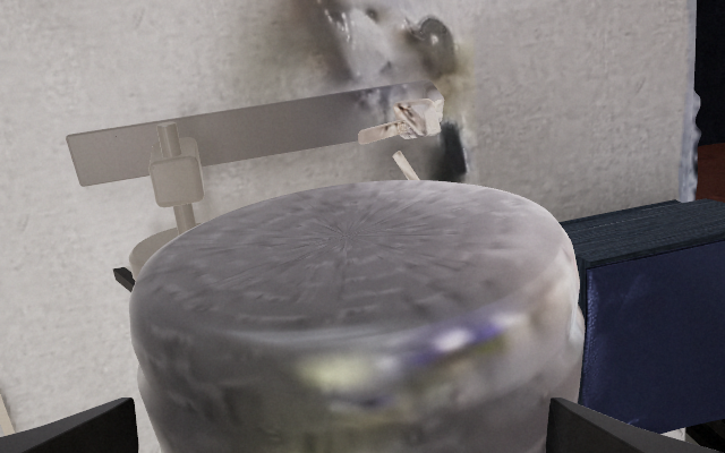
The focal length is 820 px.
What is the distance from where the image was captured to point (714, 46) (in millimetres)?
626

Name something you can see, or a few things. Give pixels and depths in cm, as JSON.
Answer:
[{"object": "grey metal bracket", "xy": [176, 178], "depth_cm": 33.0}]

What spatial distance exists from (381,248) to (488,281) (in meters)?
0.034

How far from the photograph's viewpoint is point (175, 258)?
0.205m

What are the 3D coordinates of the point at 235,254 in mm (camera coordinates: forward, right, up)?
(203, -32, -7)

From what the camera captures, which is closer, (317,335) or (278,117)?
(317,335)

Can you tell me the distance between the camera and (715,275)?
34.3 centimetres

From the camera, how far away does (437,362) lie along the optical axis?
0.158 metres

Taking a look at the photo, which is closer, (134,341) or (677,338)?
(134,341)

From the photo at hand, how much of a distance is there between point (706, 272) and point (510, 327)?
21.0 cm

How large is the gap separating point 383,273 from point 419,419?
3.4 cm

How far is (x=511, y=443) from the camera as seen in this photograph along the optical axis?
0.561 ft

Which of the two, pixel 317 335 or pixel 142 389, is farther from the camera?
pixel 142 389

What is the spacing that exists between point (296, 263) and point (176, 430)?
0.046 m

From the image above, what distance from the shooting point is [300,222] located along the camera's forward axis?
8.67 inches

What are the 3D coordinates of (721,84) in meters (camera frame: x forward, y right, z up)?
(0.639, 0.281, 0.111)

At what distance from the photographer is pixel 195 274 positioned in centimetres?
19.3

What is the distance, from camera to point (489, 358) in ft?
0.533
